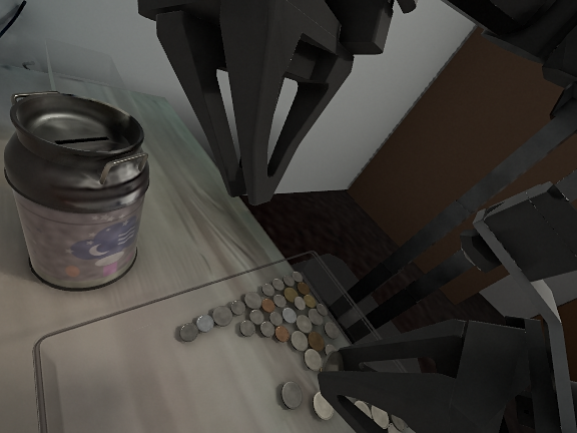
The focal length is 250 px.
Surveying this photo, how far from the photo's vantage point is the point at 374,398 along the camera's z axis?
0.12 metres

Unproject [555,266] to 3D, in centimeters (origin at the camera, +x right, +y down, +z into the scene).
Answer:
(8.3, 1.5, 8.4)

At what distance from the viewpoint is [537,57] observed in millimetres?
454

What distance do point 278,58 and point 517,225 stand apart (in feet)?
0.31

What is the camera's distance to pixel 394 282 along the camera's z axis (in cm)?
184.9

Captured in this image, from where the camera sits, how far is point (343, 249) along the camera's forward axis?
183.8 cm

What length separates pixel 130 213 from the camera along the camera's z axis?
0.21m

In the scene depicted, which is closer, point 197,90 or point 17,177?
point 197,90

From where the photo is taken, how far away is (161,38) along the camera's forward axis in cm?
9.5

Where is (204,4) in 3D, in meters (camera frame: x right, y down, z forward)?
(-0.028, -0.070, 0.081)

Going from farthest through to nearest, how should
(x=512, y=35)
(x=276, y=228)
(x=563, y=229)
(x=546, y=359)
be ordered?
(x=276, y=228) → (x=512, y=35) → (x=546, y=359) → (x=563, y=229)

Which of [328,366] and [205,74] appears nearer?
[205,74]

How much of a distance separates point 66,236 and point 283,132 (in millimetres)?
192

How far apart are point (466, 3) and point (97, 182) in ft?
1.73

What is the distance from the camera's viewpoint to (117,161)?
0.17 metres

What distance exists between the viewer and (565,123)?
510mm

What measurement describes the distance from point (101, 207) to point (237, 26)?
17.3 cm
